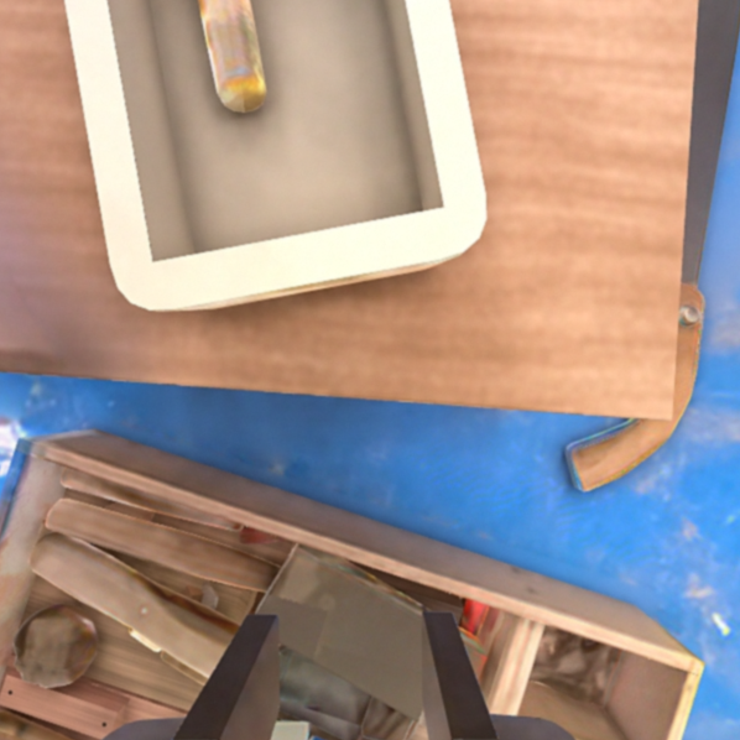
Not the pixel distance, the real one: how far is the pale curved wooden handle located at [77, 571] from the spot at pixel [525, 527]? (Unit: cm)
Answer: 33
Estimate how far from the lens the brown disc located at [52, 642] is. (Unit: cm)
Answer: 31
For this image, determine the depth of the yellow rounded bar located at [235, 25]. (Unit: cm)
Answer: 15
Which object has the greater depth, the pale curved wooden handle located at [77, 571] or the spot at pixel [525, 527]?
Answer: spot at pixel [525, 527]
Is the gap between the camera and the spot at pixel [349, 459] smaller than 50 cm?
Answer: Yes
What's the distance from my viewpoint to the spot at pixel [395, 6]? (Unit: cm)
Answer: 15
